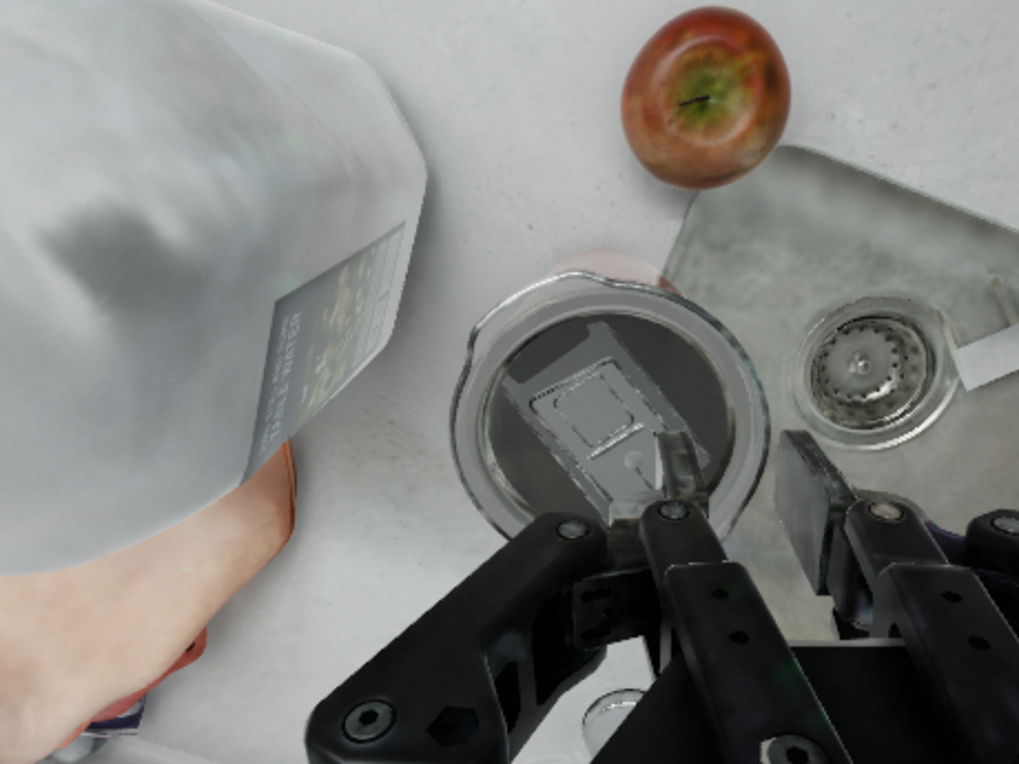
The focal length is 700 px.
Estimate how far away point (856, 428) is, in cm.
51.2
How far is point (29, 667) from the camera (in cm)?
32.5
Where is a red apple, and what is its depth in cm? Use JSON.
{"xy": [707, 56], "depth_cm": 24.4}
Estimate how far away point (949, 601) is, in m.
0.09
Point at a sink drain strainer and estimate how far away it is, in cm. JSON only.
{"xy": [865, 350], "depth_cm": 51.7}
